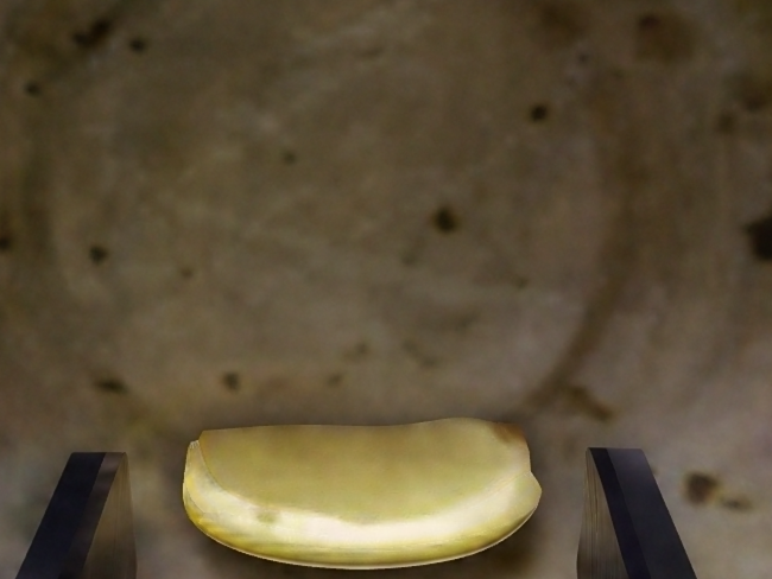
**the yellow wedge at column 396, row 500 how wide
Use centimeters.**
2.1 cm

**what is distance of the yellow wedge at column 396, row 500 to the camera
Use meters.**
0.154 m

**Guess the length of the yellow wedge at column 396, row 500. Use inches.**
2.1 in

